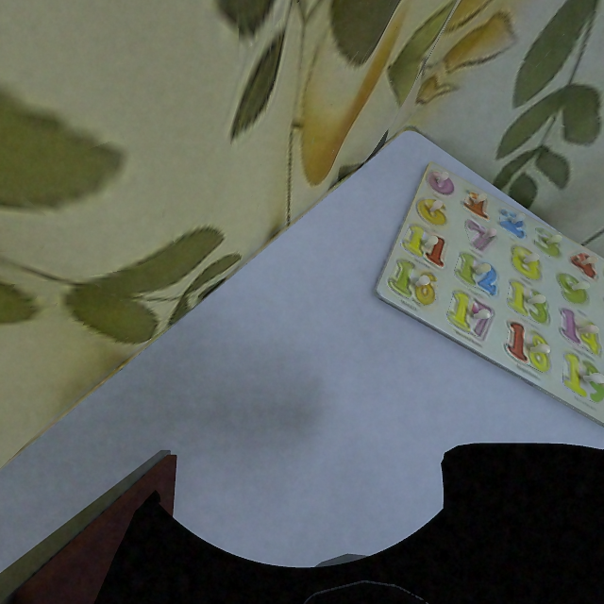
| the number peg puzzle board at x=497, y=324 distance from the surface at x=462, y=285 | 45 mm |
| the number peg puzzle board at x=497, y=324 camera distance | 204 mm |
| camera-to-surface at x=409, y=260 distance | 211 mm |
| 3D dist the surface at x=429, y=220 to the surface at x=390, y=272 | 89 mm |
